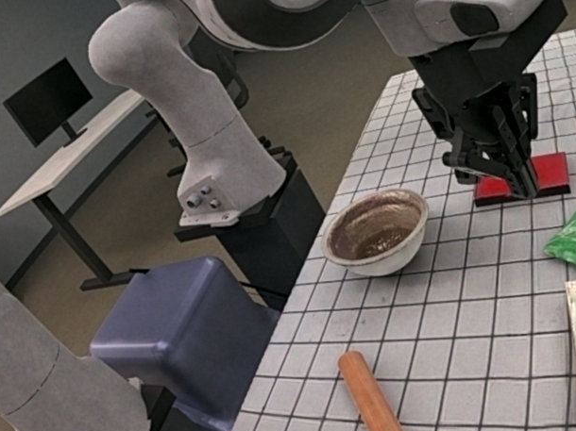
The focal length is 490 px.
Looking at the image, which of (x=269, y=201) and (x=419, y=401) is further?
(x=269, y=201)

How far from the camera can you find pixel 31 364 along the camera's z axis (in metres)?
0.428

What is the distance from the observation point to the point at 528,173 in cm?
39.1

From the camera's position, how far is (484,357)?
15.95 inches

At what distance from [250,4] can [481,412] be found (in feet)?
1.153

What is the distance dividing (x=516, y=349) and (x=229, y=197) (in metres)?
0.531

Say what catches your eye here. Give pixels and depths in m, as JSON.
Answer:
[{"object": "bowl", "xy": [398, 256], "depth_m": 0.518}]

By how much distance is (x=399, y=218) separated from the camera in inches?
23.67

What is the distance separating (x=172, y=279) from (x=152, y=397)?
0.227 m

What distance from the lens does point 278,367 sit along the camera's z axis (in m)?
0.527

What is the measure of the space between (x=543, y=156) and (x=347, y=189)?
30.6 cm

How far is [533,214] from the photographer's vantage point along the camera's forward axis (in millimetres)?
514

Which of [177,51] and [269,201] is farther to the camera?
[269,201]

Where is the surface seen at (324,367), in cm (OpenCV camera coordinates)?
(3.7, 15.8, 49.5)

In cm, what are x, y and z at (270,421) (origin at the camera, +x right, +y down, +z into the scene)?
(-1.9, 20.9, 47.0)

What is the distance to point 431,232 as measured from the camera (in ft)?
1.908

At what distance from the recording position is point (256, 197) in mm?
820

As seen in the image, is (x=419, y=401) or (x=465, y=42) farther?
(x=419, y=401)
